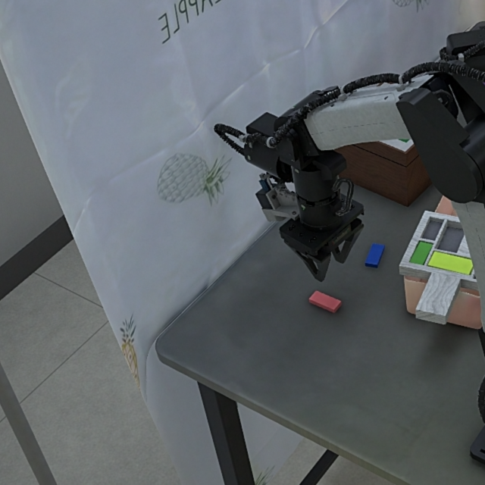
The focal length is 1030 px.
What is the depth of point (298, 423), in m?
1.31
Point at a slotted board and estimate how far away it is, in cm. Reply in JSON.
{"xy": [436, 297], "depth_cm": 133.2}
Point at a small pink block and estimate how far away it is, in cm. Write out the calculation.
Location: (318, 300)
Opposite edges: (311, 295), (339, 307)
Span in the image = √((339 − 311)² + (307 − 295)²) = 30 px
Real span ≈ 4.4 cm
Distance from the camera = focal length × real span / span in the image = 1030 × 4.4 / 30 = 151.1 cm
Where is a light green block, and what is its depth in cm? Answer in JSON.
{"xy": [437, 261], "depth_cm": 138.1}
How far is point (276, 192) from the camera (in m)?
1.38
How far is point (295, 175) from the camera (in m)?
1.28
